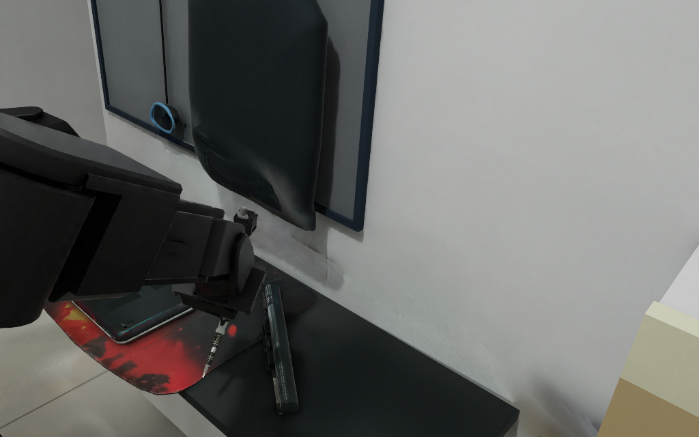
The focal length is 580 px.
From where this photo was taken, how far away is the spot at (322, 302)? Round it.
1.02 metres
From where this photo was taken, how far away is the black laptop battery at (282, 386)? Round it.
0.81 metres
From where this photo was taken, how far away is the blue trimmed black disc at (166, 113)? Round it.
1.11 metres
From where this photo was taken, how far away is the black rounded slab at (252, 136)? Round it.
0.88 metres
From where this photo was taken, how far away is the spot at (679, 433)? Round it.
0.48 metres
From where this photo was taken, how far away is the spot at (216, 211)? Round it.
0.58 metres
Which is further into the scene, the spot at (225, 35) or the spot at (158, 62)?
the spot at (158, 62)
how far the black rounded slab at (252, 136) from the blue trimmed black disc at (166, 113)
Round it.
0.32 metres
